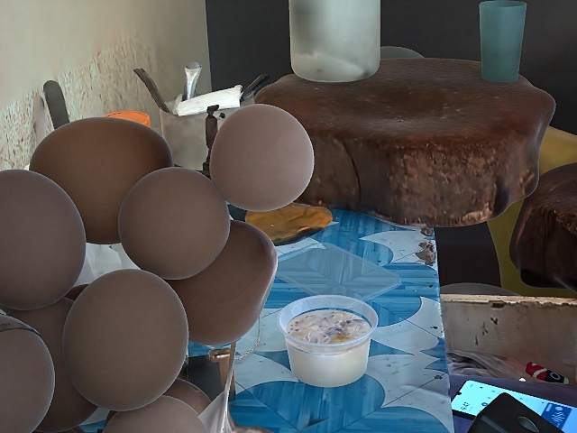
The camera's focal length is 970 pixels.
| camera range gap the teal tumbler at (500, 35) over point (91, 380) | 82.5 centimetres |
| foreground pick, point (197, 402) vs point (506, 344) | point (197, 402) |
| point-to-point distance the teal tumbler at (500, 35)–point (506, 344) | 52.2 centimetres |
